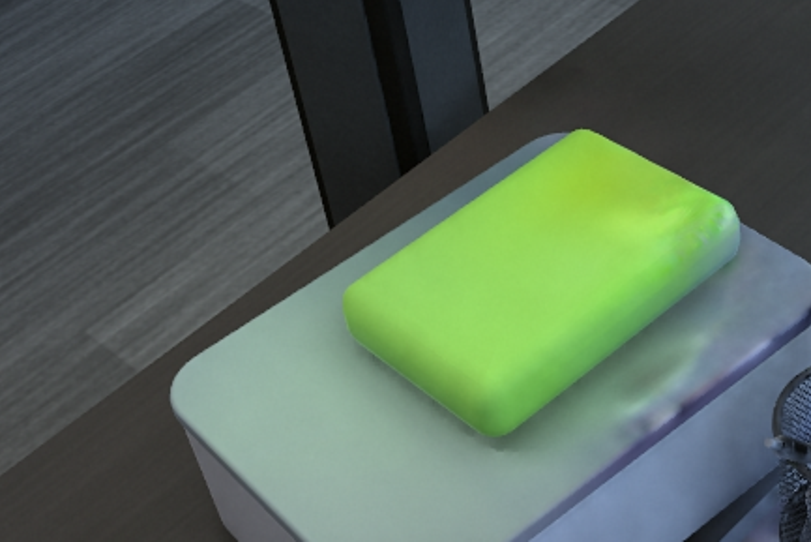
In the real world, the longest dimension of the green block is about 18.6 cm.
The estimated depth of the green block from the camera is 86.8 cm.
